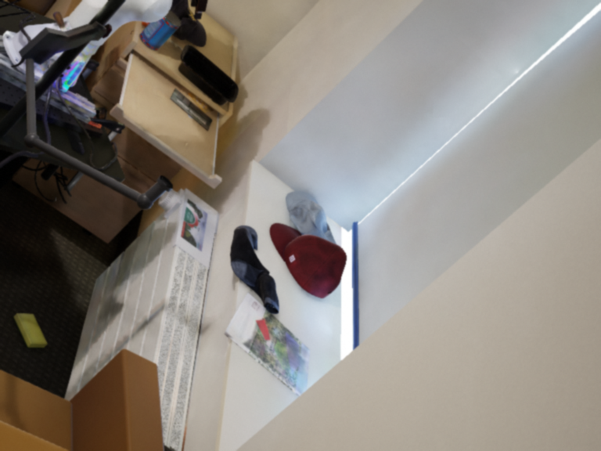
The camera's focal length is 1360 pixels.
- Compared with the dark blue cloth at (264, 283), is the dark flat rectangle at (176, 98) closer to the camera? Reply YES or NO.
- NO
- Say how far the blue cap at (303, 218) is from the blue can at (163, 27). Roughly is fine. Tell me briefly.
- I get 0.7 metres.
- How far is the dark red cap at (309, 255) from me, looking through this camera? Roughly is fine. Tell me briefly.
- Approximately 3.8 metres.
- Taking depth into account, what's the distance between the dark red cap at (309, 255) and the dark blue cloth at (264, 283)? Roughly is fine. Tell me briefly.
- The distance is about 0.3 metres.
- Which of the printed paper at (254, 337) and the blue can at (163, 27) is the camera farther from? Tell me briefly.
- The blue can sits farther back.
- Depth to pixel (515, 160), please. Roughly is fine. Tell me briefly.
- 3.6 metres from the camera.
- please estimate depth for the open wooden drawer at (147, 121)
Roughly is fine. Tell me briefly.
- About 3.9 metres from the camera.
- farther from camera: pixel (30, 138) or pixel (444, 164)? Tell me briefly.
- It's pixel (444, 164).
